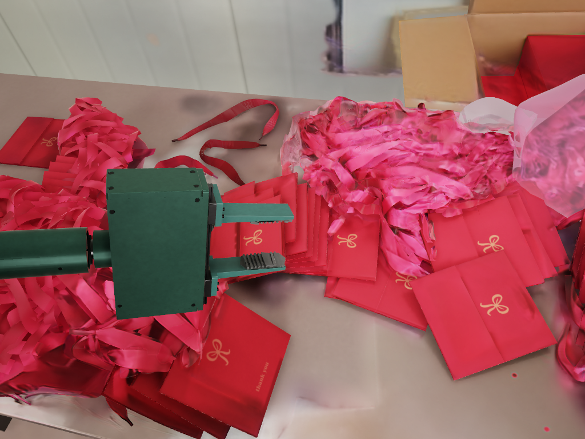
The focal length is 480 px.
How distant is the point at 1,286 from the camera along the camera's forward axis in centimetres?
65.3

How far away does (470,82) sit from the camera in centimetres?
105.9

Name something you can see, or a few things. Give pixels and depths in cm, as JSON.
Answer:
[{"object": "gift bag", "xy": [552, 244], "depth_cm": 69.5}, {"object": "red ribbon", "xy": [243, 144], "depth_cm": 92.5}]

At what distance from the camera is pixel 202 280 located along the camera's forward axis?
0.487m

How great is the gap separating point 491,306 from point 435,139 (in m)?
0.297

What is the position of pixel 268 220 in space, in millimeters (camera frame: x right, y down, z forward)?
(-24, 1, 480)

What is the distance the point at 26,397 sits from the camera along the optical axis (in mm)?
649

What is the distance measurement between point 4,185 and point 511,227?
803mm

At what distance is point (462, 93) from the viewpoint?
1.041 meters

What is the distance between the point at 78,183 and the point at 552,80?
1.056 m

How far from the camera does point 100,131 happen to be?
85.5 cm

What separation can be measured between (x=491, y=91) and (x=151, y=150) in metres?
0.945

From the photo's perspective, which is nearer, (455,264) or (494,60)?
(455,264)

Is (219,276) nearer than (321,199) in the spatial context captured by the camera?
Yes

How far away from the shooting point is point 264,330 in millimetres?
644

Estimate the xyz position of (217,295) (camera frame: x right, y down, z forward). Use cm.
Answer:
(-9.5, 9.6, 60.7)

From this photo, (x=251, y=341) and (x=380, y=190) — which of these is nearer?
(x=251, y=341)

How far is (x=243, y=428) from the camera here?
0.585 metres
